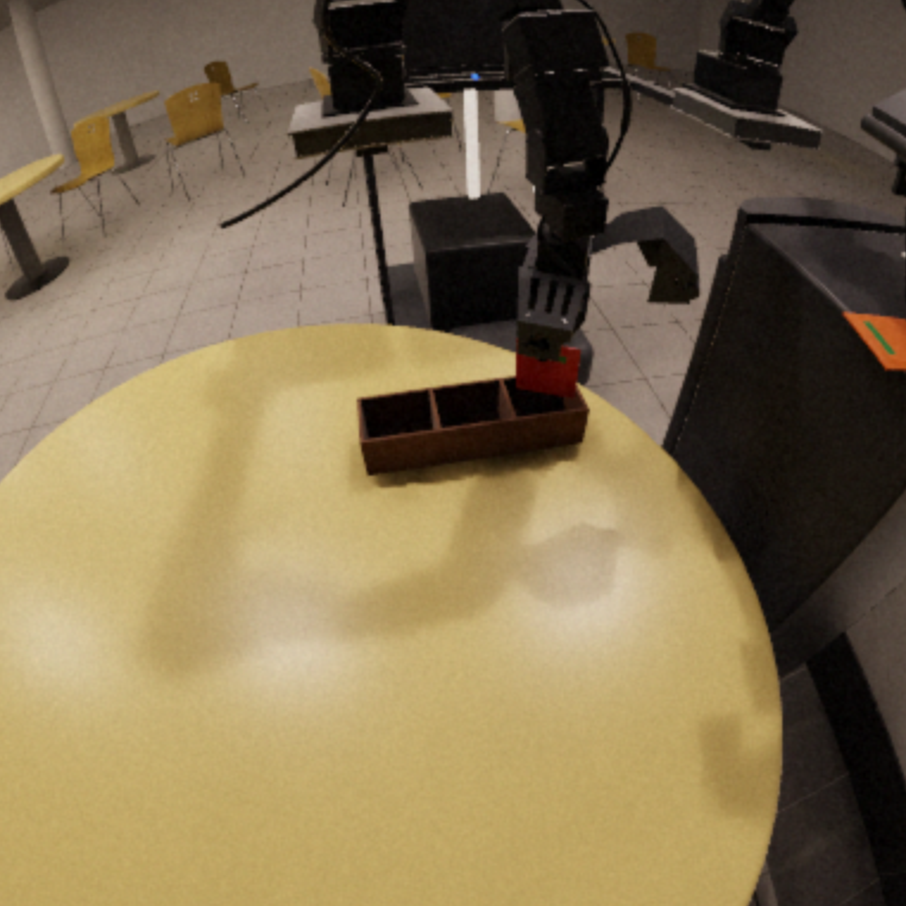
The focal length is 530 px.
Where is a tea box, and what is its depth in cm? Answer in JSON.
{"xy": [491, 403], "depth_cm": 60.3}
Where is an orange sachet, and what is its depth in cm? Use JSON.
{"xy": [885, 336], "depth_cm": 28.0}
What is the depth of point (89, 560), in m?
0.51
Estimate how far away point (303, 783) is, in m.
0.35
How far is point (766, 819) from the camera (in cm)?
29.0
